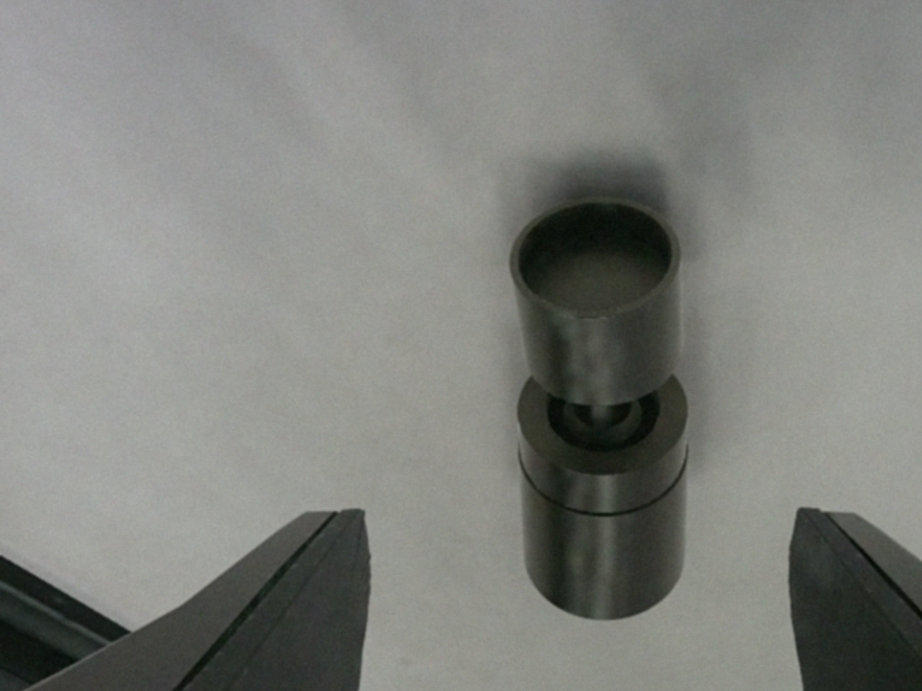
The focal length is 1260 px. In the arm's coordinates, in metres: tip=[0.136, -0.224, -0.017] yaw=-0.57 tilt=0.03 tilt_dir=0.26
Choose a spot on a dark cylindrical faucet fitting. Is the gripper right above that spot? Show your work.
Dark cylindrical faucet fitting: at (562, 273)
Going straight down, the gripper lands at: (567, 184)
Error right in the picture ≈ -0.002 m
Error up in the picture ≈ -0.007 m
Picture right, in the arm's axes = (cos(yaw), sin(yaw)) = (cos(-0.57), sin(-0.57)) = (0.842, -0.540)
Picture up, in the arm's axes = (-sin(yaw), cos(yaw)) = (0.540, 0.842)
Move = error right * picture right + error up * picture up = -0.002 * (0.842, -0.540) + (-0.007) * (0.540, 0.842) = (-0.005, -0.005) m
Goal = tip + move = (0.136, -0.224) + (-0.005, -0.005) = (0.131, -0.229) m
Distance to move = sqrt((-0.005)^2 + (-0.005)^2) = 0.007 m
Lined up (within 0.02 m)? 0.007 < 0.02, so yes
